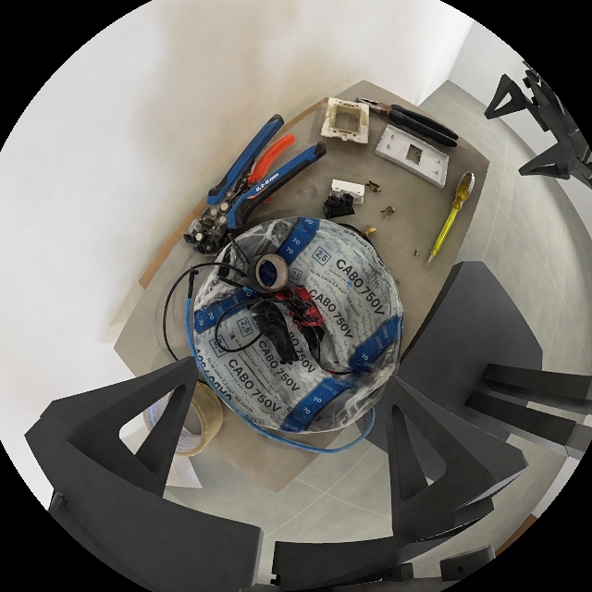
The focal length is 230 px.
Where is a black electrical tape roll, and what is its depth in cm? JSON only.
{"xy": [281, 281], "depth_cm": 23.7}
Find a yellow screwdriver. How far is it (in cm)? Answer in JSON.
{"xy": [460, 199], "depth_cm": 26.4}
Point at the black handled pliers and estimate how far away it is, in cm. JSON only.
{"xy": [416, 123], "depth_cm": 28.0}
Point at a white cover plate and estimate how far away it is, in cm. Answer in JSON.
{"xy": [437, 161], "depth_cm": 28.9}
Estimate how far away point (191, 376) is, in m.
0.102
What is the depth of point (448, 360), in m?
0.482
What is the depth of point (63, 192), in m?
0.111
